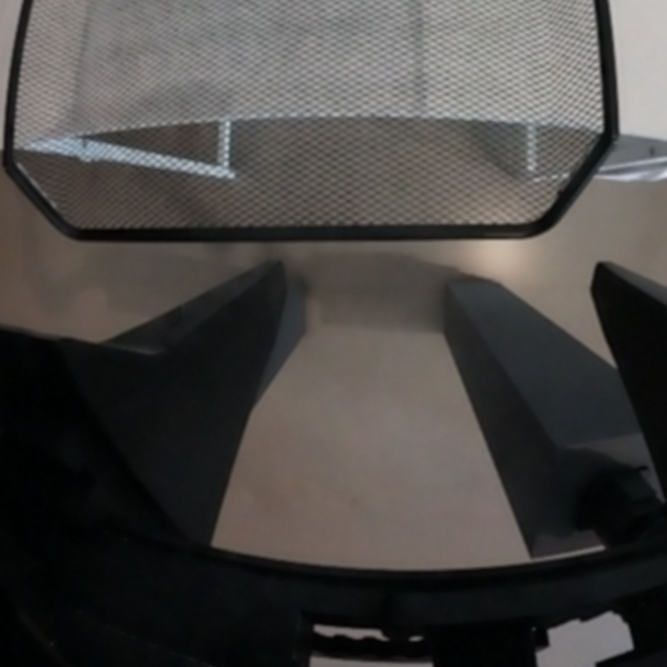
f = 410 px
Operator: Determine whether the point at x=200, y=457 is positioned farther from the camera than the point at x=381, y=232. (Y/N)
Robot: N.
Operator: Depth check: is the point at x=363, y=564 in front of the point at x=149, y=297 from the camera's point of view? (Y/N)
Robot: N.
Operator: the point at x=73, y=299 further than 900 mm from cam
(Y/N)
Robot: Y.
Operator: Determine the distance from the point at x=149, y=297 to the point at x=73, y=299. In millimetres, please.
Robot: Roughly 328 mm in a straight line.
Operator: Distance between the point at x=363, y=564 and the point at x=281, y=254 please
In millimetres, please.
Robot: About 1100 mm, straight-line.
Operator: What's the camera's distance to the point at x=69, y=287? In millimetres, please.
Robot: Roughly 1193 mm.
